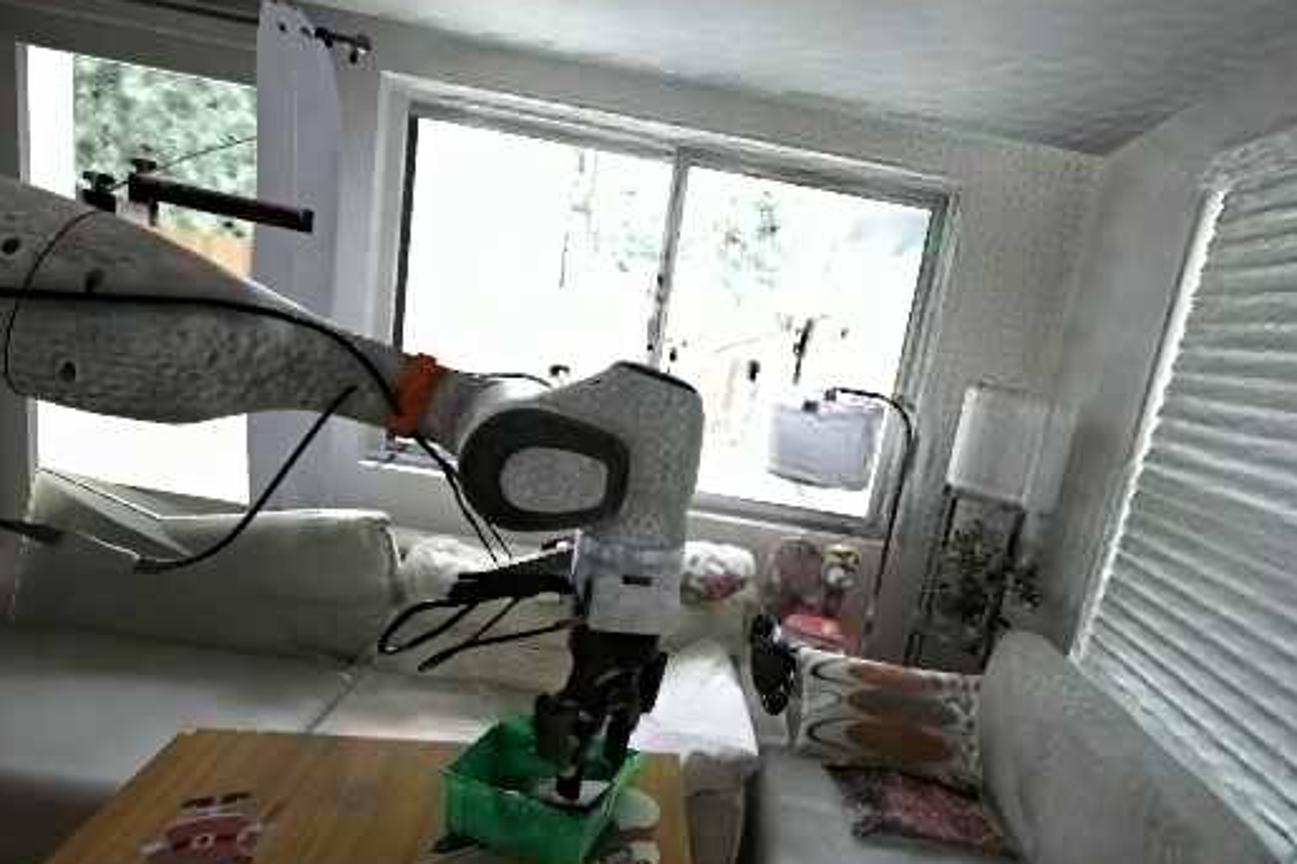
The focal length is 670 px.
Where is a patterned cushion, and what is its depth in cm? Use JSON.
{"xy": [890, 711], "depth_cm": 166.6}
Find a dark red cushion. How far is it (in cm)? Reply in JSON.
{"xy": [950, 822], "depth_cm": 144.1}
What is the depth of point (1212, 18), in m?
1.337
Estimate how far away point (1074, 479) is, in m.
1.921
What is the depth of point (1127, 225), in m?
1.865
